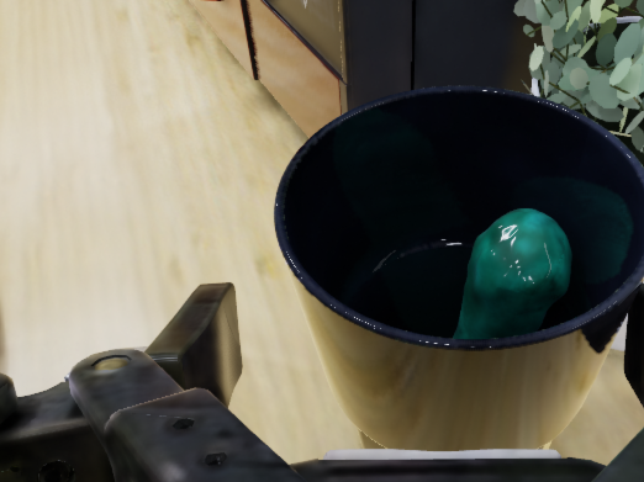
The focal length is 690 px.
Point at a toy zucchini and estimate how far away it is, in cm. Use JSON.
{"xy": [503, 271], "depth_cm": 16.2}
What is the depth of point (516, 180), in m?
0.18
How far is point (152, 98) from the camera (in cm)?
39.1
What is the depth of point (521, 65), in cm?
30.5
